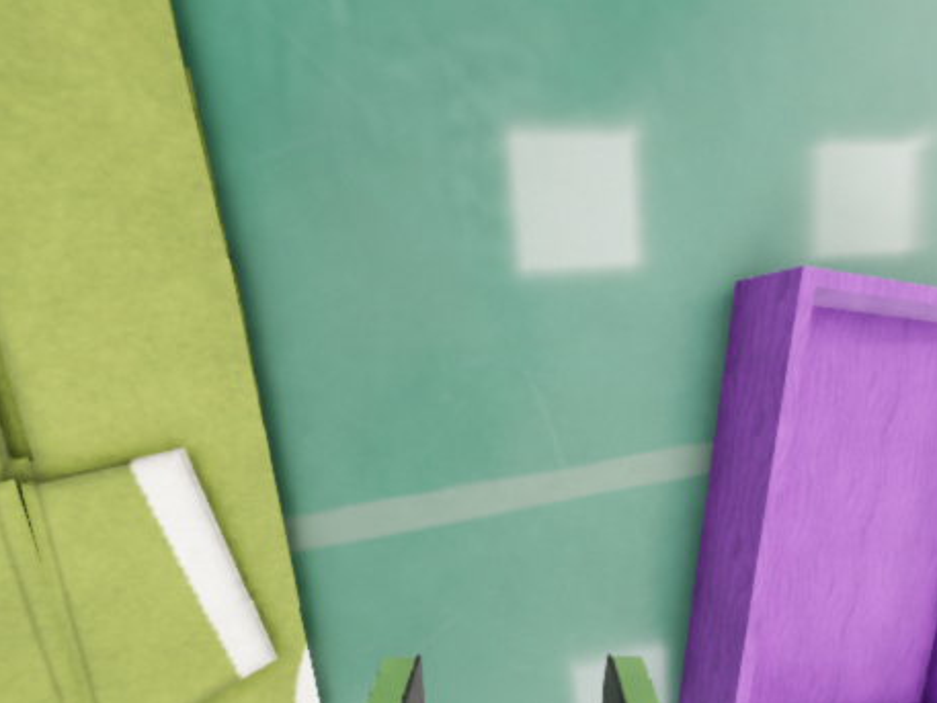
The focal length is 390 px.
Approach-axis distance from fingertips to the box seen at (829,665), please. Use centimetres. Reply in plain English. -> The fingertips would draw level with the box seen at (829,665) after a forward move of 13.7 centimetres.
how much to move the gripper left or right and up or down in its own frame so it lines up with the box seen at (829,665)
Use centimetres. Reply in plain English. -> In the gripper's frame, pointing the fingers straight at the box seen at (829,665) calls for a shift of 20.0 centimetres to the right and 12.0 centimetres down.
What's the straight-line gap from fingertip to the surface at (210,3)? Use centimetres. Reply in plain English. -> Distance from the claw tips to the surface at (210,3) is estimated at 25.0 centimetres.
